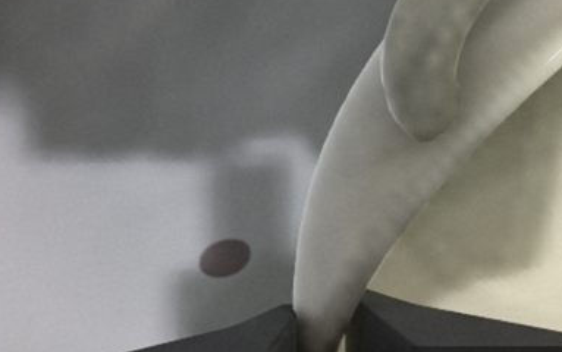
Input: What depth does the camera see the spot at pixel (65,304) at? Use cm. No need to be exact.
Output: I'd say 31 centimeters.
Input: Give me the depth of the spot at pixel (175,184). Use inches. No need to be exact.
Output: I'd say 11 inches.
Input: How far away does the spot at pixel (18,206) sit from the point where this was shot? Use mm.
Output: 277 millimeters.
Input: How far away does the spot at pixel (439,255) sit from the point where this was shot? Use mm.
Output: About 202 millimeters from the camera.
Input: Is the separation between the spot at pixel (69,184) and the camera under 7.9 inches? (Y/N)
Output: N.
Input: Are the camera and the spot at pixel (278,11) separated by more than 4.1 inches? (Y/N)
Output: Y.
